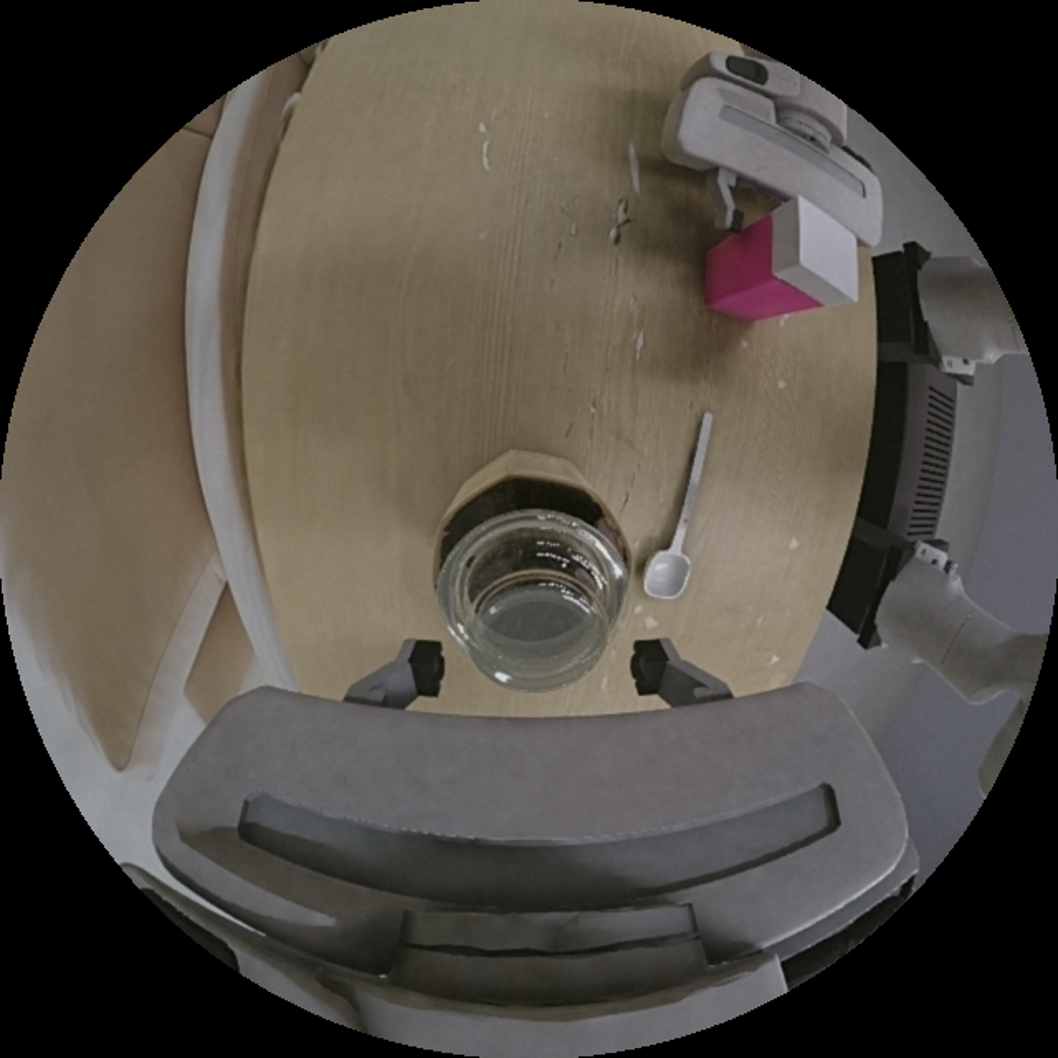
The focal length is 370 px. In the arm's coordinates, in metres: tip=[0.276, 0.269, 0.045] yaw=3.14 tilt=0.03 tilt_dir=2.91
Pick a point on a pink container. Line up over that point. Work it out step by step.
Pink container: pixel (744, 276)
Going straight down, the gripper lands at: (537, 643)
Error right in the image ≈ 0.154 m
Error up in the image ≈ 0.202 m
Image right, in the arm's axes = (cos(yaw), sin(yaw)) = (cos(3.14), sin(3.14)) = (-1.000, 0.002)
Image up, in the arm's axes = (-sin(yaw), cos(yaw)) = (-0.002, -1.000)
Move = error right × image right + error up × image up = 0.154 × (-1.000, 0.002) + 0.202 × (-0.002, -1.000) = (-0.154, -0.202) m
Target = tip + move = (0.276, 0.269) + (-0.154, -0.202) = (0.122, 0.067) m
Length of the move = √((-0.154)² + (-0.202)²) = 0.254 m
Already lined up (within 0.02 m)? 0.254 ≥ 0.02, so no
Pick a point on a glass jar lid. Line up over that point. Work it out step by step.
Glass jar lid: pixel (541, 612)
Going straight down, the gripper lands at: (537, 643)
Error right in the image ≈ 0.001 m
Error up in the image ≈ 0.016 m
Image right, in the arm's axes = (cos(yaw), sin(yaw)) = (cos(3.14), sin(3.14)) = (-1.000, 0.002)
Image up, in the arm's axes = (-sin(yaw), cos(yaw)) = (-0.002, -1.000)
Move = error right × image right + error up × image up = 0.001 × (-1.000, 0.002) + 0.016 × (-0.002, -1.000) = (-0.001, -0.016) m
Target = tip + move = (0.276, 0.269) + (-0.001, -0.016) = (0.275, 0.253) m
Length of the move = √((-0.001)² + (-0.016)²) = 0.016 m
Already lined up (within 0.02 m)? 0.016 < 0.02, so yes
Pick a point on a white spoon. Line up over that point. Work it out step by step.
White spoon: pixel (662, 574)
Going straight down, the gripper lands at: (537, 643)
Error right in the image ≈ 0.129 m
Error up in the image ≈ -0.059 m, ignoring height (the point only appears above the landing spot because of the viewpoint)
Image right, in the arm's axes = (cos(yaw), sin(yaw)) = (cos(3.14), sin(3.14)) = (-1.000, 0.002)
Image up, in the arm's axes = (-sin(yaw), cos(yaw)) = (-0.002, -1.000)
Move = error right × image right + error up × image up = 0.129 × (-1.000, 0.002) + (-0.059) × (-0.002, -1.000) = (-0.129, 0.059) m
Target = tip + move = (0.276, 0.269) + (-0.129, 0.059) = (0.147, 0.328) m
Length of the move = √((-0.129)² + 0.059²) = 0.142 m
Already lined up (within 0.02 m)? 0.142 ≥ 0.02, so no
